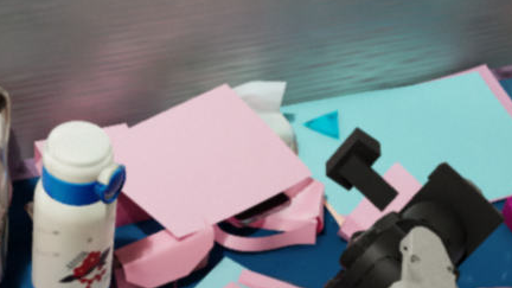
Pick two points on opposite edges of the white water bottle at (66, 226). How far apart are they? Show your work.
Real size: about 7.2 cm
Opposite edges: (33, 222), (113, 233)
Size in the image = sqrt((113 - 33)^2 + (233 - 222)^2) = 81 px
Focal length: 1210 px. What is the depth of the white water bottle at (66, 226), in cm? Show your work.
Distance from the camera = focal length * real size / size in the image = 1210 * 7.2 / 81 = 107.6 cm
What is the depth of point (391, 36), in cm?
145.9
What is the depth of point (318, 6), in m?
1.369
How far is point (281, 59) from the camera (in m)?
1.403
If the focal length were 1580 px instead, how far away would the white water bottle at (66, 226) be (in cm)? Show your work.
Distance from the camera = focal length * real size / size in the image = 1580 * 7.2 / 81 = 140.4 cm
